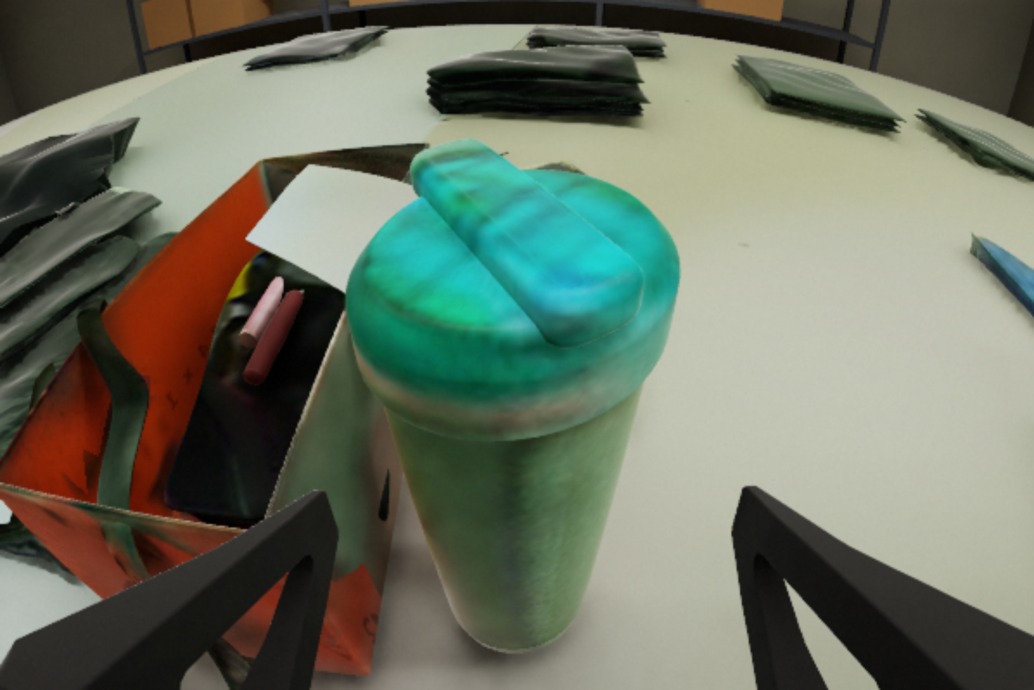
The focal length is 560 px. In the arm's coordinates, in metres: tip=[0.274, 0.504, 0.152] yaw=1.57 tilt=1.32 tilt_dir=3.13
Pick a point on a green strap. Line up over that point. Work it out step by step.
Green strap: at (130, 383)
Where the gripper would land: (535, 687)
Error right in the picture: about -0.163 m
Error up in the picture: about 0.065 m
Picture right, in the arm's axes = (cos(yaw), sin(yaw)) = (cos(1.57), sin(1.57)) = (0.001, 1.000)
Picture up, in the arm's axes = (-sin(yaw), cos(yaw)) = (-1.000, 0.001)
Move = error right * picture right + error up * picture up = -0.163 * (0.001, 1.000) + 0.065 * (-1.000, 0.001) = (-0.065, -0.163) m
New position = tip + move = (0.274, 0.504) + (-0.065, -0.163) = (0.209, 0.341) m
Length of the move = sqrt((-0.065)^2 + (-0.163)^2) = 0.175 m
Lined up before the move (within 0.02 m)? 0.175 >= 0.02, so no
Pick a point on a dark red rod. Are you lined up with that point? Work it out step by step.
Dark red rod: at (294, 301)
Where the gripper would land: (535, 687)
Error right in the picture: about -0.142 m
Error up in the picture: about 0.181 m
Picture right, in the arm's axes = (cos(yaw), sin(yaw)) = (cos(1.57), sin(1.57)) = (0.001, 1.000)
Picture up, in the arm's axes = (-sin(yaw), cos(yaw)) = (-1.000, 0.001)
Move = error right * picture right + error up * picture up = -0.142 * (0.001, 1.000) + 0.181 * (-1.000, 0.001) = (-0.181, -0.142) m
New position = tip + move = (0.274, 0.504) + (-0.181, -0.142) = (0.093, 0.362) m
Length of the move = sqrt((-0.181)^2 + (-0.142)^2) = 0.230 m
Lined up (within 0.02 m)? 0.230 >= 0.02, so no
